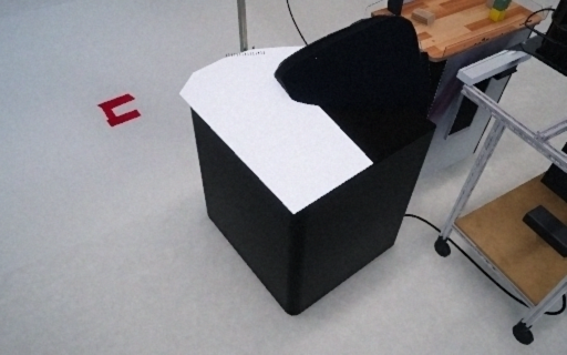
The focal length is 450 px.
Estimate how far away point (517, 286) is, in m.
1.110
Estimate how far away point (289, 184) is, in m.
0.891
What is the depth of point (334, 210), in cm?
94.9
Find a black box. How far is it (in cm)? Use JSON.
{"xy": [271, 166], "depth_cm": 92.1}
